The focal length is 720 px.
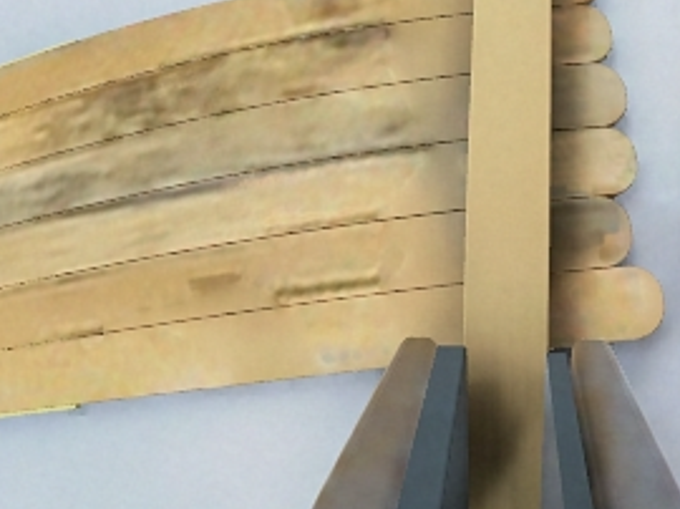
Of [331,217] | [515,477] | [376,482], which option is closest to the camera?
[376,482]

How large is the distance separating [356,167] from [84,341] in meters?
0.047

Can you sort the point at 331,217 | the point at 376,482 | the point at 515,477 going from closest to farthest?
the point at 376,482
the point at 515,477
the point at 331,217

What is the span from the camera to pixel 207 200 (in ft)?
0.335

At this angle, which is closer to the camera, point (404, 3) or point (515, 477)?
point (515, 477)

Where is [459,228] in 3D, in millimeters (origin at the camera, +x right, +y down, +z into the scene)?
(16, -3, 93)

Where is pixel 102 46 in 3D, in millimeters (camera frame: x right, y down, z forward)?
(-40, -34, 112)

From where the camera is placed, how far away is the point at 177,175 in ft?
0.341

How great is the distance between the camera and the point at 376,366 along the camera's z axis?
0.092 meters

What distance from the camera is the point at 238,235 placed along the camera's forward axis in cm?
10.0

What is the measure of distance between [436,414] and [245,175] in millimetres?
54

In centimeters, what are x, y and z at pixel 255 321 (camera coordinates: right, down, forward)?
(-1.2, 0.9, 9.7)

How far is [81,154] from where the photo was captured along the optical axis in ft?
0.357

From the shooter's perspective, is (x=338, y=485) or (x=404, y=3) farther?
(x=404, y=3)

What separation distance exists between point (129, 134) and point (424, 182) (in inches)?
1.82

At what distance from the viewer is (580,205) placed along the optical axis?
90 mm

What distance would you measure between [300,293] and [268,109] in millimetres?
27

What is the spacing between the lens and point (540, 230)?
7.9 cm

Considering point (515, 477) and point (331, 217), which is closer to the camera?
point (515, 477)

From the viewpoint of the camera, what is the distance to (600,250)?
3.48 inches

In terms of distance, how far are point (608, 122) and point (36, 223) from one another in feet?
0.284

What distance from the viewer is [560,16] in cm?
9.5

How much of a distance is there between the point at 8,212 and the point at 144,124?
0.027 m
